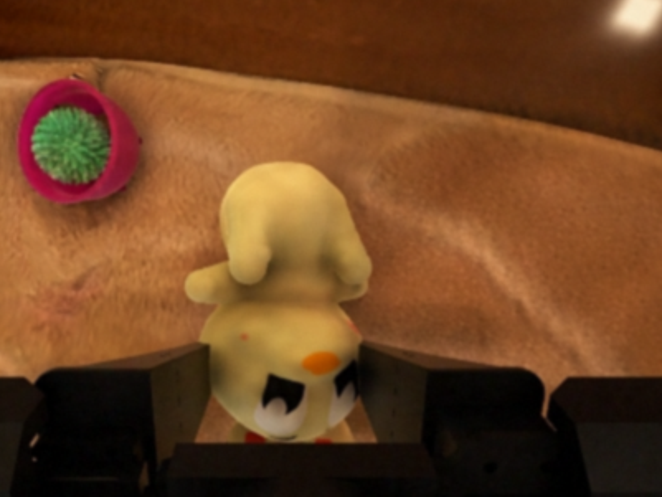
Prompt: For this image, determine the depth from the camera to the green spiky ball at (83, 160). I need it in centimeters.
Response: 26.2 cm

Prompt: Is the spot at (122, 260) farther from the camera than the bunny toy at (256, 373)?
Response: yes

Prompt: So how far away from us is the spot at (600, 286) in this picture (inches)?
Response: 9.4 in

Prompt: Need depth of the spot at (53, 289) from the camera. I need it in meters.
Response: 0.302 m

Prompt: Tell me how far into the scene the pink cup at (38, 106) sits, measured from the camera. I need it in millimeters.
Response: 266 mm

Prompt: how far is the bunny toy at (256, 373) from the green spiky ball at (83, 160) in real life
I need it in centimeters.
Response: 15.5 cm

